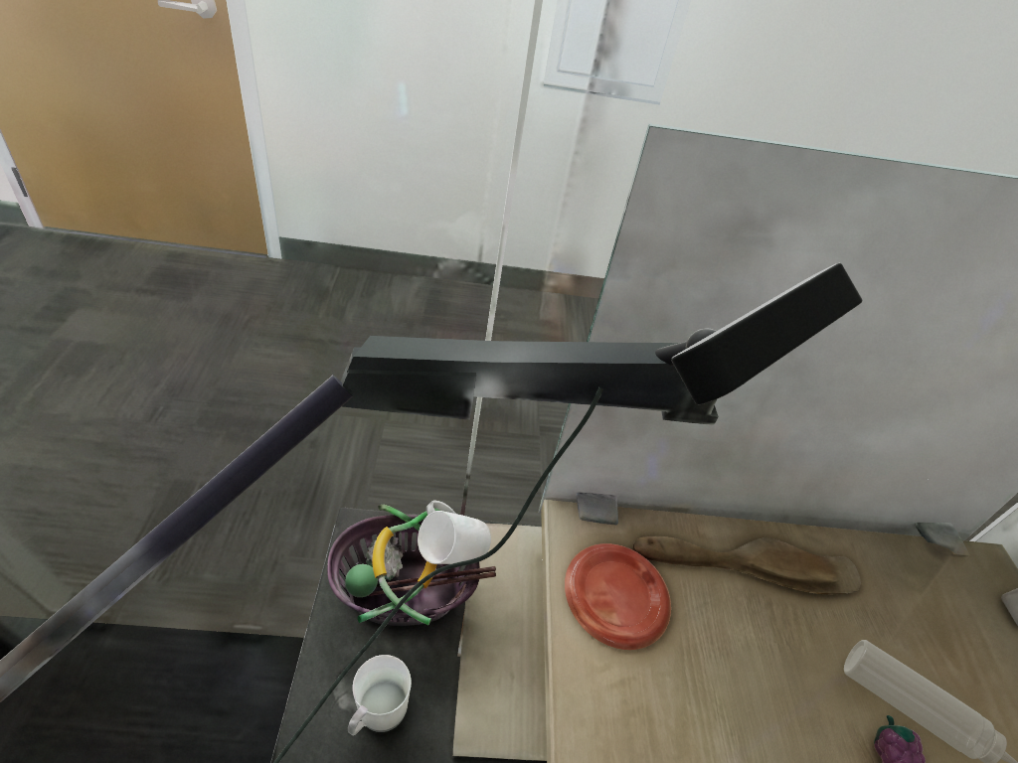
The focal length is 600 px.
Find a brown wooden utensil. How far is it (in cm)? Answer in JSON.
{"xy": [795, 570], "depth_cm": 85.2}
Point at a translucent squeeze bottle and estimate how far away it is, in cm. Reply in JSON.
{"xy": [937, 717], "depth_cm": 69.8}
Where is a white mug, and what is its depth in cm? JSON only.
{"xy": [382, 698], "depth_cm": 82.0}
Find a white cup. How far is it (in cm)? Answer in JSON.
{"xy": [444, 534], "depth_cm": 89.8}
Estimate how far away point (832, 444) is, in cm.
84.1
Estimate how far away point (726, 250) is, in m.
0.65
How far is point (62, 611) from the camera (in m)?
0.43
